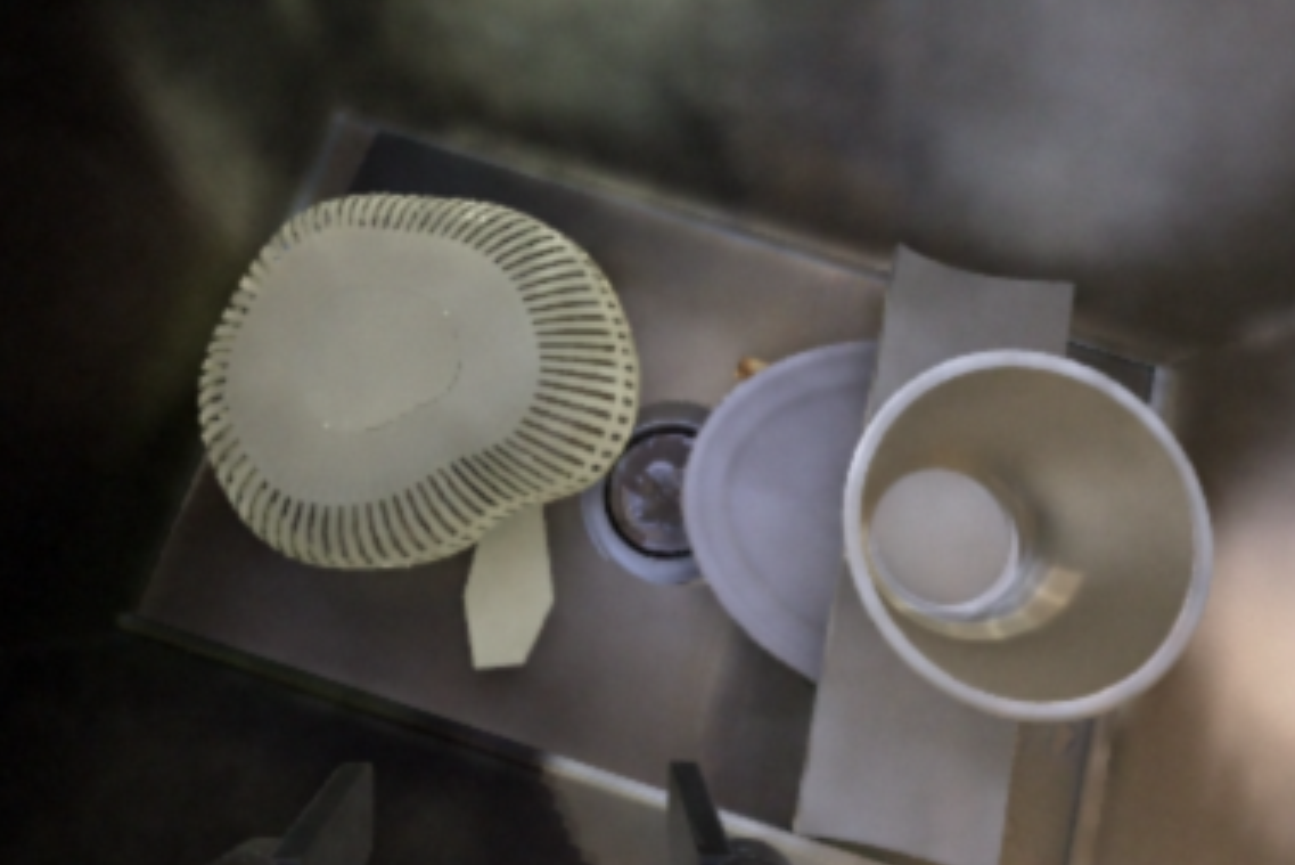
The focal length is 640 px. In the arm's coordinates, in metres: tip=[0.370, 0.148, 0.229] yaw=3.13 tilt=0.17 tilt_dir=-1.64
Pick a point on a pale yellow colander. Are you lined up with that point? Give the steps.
Pale yellow colander: pixel (404, 398)
Spot straight below the gripper: (552, 659)
Gap right in the image ~ -0.057 m
Gap up in the image ~ 0.119 m
Image right, in the arm's axes = (cos(yaw), sin(yaw)) = (cos(3.13), sin(3.13)) = (-1.000, 0.012)
Image up, in the arm's axes = (-sin(yaw), cos(yaw)) = (-0.012, -1.000)
Move = gap right * image right + gap up * image up = -0.057 * (-1.000, 0.012) + 0.119 * (-0.012, -1.000) = (0.056, -0.120) m
Target = tip + move = (0.370, 0.148) + (0.056, -0.120) = (0.426, 0.028) m
Length of the move = sqrt(0.056**2 + (-0.120)**2) = 0.132 m
Lined up (within 0.02 m)? 0.132 >= 0.02, so no
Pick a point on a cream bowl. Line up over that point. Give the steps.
Cream bowl: pixel (1054, 572)
Spot straight below the gripper: (552, 659)
Gap right in the image ~ 0.248 m
Gap up in the image ~ 0.053 m
Image right, in the arm's axes = (cos(yaw), sin(yaw)) = (cos(3.13), sin(3.13)) = (-1.000, 0.012)
Image up, in the arm's axes = (-sin(yaw), cos(yaw)) = (-0.012, -1.000)
Move = gap right * image right + gap up * image up = 0.248 * (-1.000, 0.012) + 0.053 * (-0.012, -1.000) = (-0.249, -0.050) m
Target = tip + move = (0.370, 0.148) + (-0.249, -0.050) = (0.121, 0.098) m
Length of the move = sqrt((-0.249)**2 + (-0.050)**2) = 0.254 m
Lined up before moving (within 0.02 m)? 0.254 >= 0.02, so no
